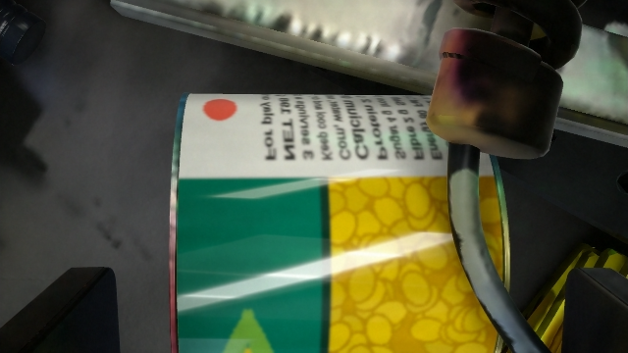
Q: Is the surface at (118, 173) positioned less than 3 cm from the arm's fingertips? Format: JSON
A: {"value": false}
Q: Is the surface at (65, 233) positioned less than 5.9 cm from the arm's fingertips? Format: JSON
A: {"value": false}
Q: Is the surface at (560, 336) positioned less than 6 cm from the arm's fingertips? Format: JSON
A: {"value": false}
